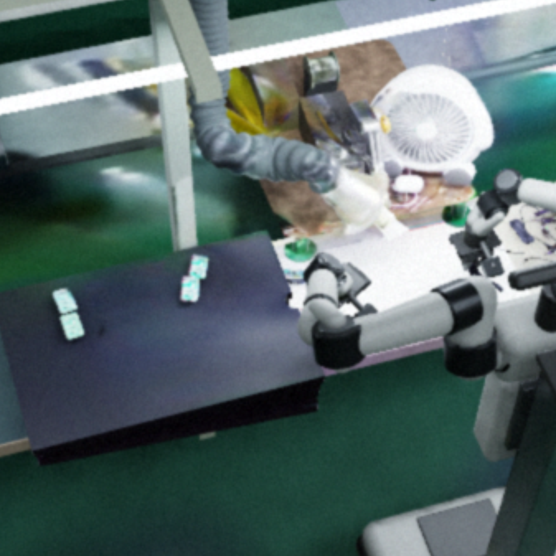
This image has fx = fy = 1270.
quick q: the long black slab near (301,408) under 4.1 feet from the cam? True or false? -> false
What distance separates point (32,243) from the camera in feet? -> roughly 9.9 feet
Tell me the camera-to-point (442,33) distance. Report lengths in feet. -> roughly 11.4 feet
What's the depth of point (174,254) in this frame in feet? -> roughly 9.4 feet
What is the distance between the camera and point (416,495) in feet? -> roughly 11.2 feet
